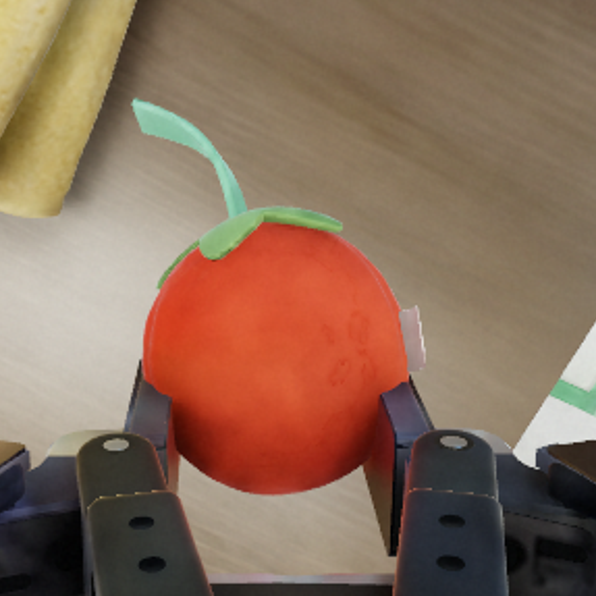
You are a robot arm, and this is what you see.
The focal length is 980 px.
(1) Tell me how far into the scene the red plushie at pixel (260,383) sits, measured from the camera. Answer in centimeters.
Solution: About 16.4 centimeters.
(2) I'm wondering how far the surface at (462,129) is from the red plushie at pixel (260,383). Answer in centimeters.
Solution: About 13.3 centimeters.
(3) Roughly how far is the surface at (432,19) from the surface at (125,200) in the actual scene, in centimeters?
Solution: About 9.7 centimeters.
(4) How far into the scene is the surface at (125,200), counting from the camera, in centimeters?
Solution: About 26.9 centimeters.
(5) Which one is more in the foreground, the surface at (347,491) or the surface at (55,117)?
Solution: The surface at (55,117).
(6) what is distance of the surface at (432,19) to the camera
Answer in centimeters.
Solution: About 26.1 centimeters.
